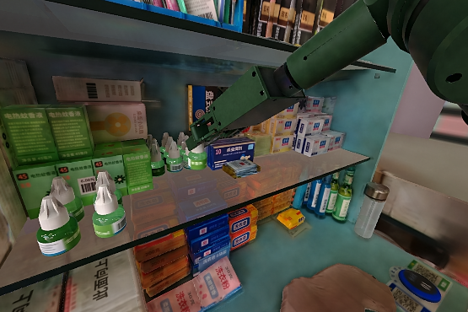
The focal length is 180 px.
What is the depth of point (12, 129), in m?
0.256
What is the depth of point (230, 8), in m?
0.293
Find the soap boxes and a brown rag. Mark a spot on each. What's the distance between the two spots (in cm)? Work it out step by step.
Soap boxes: at (277, 128), depth ≈ 58.6 cm
Brown rag: at (330, 300), depth ≈ 43.0 cm
Offset across the image ≈ 42.9 cm
Depth offset = 58.6 − 43.0 = 15.6 cm
Straight-line distance = √(offset across the image² + depth offset²) = √(42.9² + 15.6²) = 45.6 cm
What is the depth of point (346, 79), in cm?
66.7
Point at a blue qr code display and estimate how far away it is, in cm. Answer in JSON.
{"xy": [419, 298], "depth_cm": 46.5}
